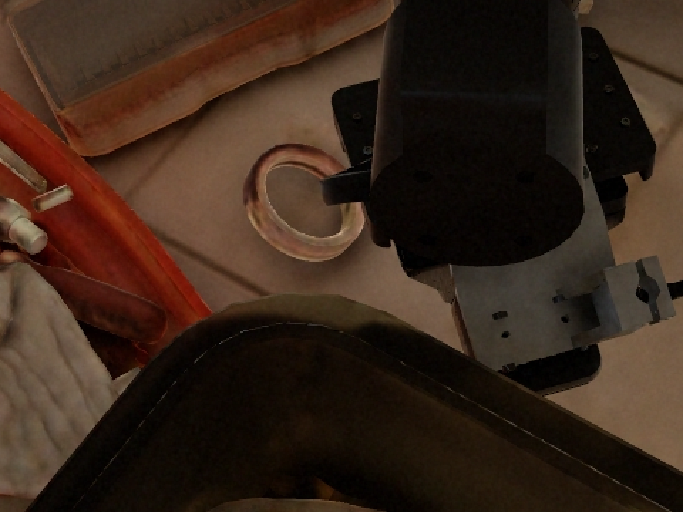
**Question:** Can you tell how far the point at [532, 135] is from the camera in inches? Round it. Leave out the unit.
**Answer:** 13

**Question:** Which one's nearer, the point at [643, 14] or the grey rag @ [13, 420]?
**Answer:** grey rag @ [13, 420]

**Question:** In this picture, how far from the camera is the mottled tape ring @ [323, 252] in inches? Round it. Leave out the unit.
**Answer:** 24

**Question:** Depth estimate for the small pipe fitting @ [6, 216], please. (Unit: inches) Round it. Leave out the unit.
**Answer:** 24

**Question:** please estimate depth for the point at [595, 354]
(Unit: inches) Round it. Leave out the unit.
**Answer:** 18

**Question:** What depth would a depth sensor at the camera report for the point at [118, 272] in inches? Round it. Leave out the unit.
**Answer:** 25

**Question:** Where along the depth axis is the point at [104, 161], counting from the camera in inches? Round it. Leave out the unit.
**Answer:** 27

